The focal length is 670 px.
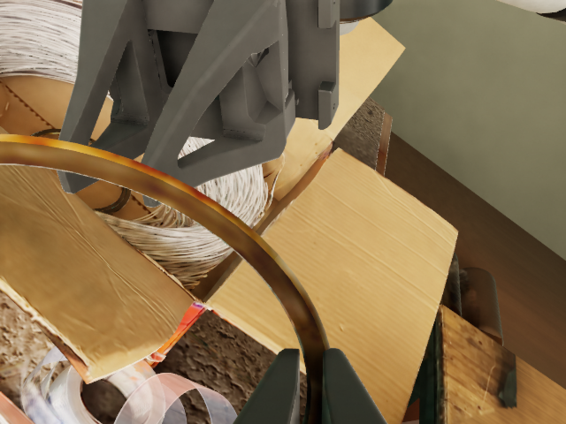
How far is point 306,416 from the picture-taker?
0.386ft

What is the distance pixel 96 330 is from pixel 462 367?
37.72 inches

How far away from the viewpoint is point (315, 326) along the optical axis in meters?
0.107

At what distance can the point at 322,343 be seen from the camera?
10.8 cm

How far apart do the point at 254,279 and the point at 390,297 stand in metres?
0.116

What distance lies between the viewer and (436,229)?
61.9cm

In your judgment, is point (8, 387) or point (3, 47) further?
point (3, 47)

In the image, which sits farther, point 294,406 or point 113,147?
point 113,147

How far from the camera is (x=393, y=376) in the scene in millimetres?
446

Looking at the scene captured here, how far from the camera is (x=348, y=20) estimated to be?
0.335 metres

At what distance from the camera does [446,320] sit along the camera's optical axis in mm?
1193

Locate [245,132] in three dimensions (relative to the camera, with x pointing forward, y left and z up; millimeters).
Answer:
(251, 14, 30)

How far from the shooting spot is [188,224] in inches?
20.95

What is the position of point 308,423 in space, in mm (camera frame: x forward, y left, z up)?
(118, -4, -38)

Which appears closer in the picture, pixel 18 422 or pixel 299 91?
pixel 299 91

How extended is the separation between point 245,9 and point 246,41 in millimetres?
11
